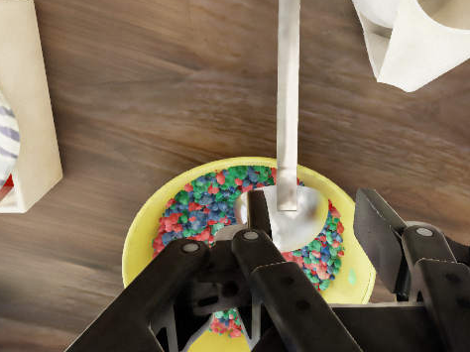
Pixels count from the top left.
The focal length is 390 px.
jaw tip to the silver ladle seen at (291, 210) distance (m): 0.069
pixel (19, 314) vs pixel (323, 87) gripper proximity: pixel (323, 87)
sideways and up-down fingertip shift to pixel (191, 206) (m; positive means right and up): -0.061, -0.051
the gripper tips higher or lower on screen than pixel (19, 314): higher
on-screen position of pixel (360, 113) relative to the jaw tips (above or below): above
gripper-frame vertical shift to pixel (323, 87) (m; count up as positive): 0.027
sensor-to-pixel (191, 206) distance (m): 0.284
